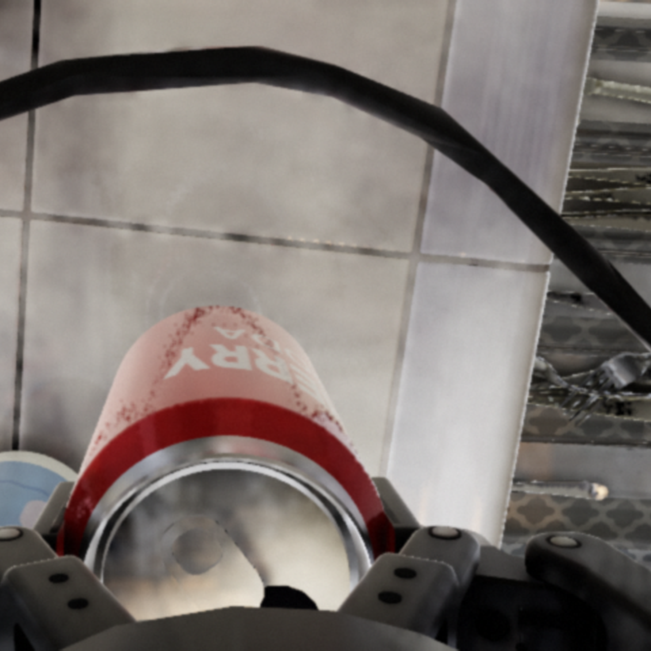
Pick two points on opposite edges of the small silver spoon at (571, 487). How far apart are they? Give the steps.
Actual size ≈ 6.3 cm
Endpoints: (521, 482), (608, 492)
Size in the image = √((608 − 521)² + (492 − 482)²) = 88 px
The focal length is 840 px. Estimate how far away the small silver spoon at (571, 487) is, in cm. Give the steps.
Distance from the camera = focal length × actual size ÷ size in the image = 840 × 6.3 ÷ 88 = 60.1 cm
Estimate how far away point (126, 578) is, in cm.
15.6
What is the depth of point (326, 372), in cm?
33.9
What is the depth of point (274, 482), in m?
0.15
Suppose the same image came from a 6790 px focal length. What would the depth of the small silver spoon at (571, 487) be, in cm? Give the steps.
Distance from the camera = focal length × actual size ÷ size in the image = 6790 × 6.3 ÷ 88 = 486.1 cm
